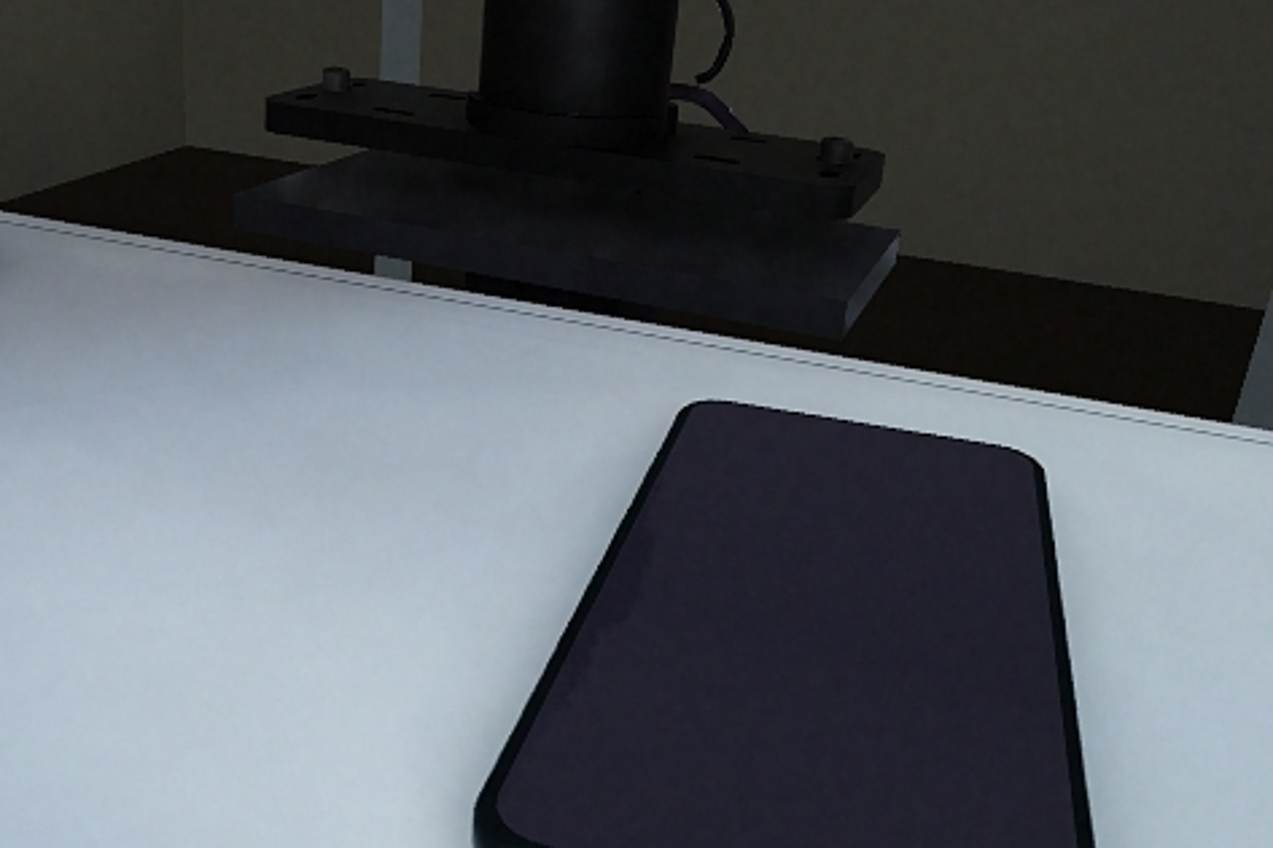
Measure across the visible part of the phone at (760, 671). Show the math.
Physical size ≈ 7.5 cm
Edge pixels: (568, 624), (1081, 750)
Size in pixels = √((1081 - 568)² + (750 - 624)²) = 528 px
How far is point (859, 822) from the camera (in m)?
0.180
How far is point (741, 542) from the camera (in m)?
0.251
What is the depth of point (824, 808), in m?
0.182
